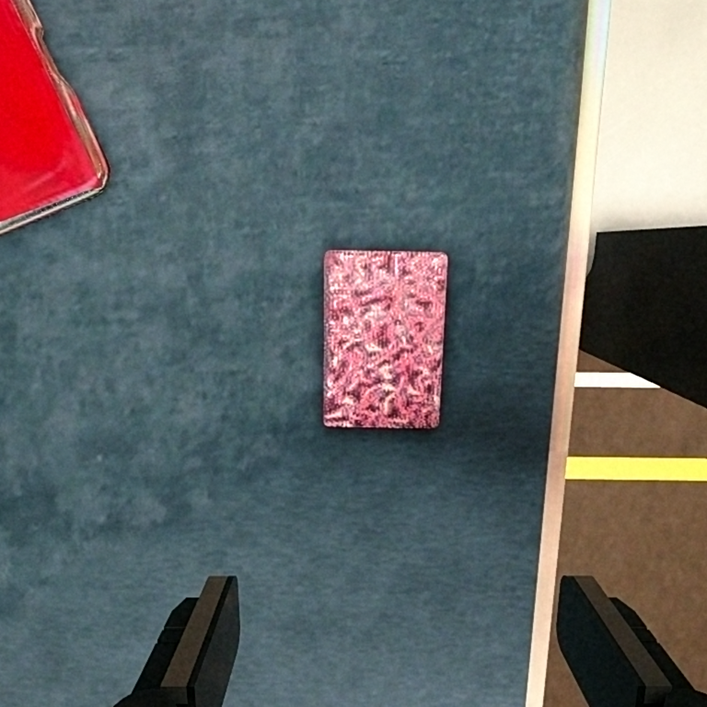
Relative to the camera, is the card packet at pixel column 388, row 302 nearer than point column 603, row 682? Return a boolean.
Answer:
False
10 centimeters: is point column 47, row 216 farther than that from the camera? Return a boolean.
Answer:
True
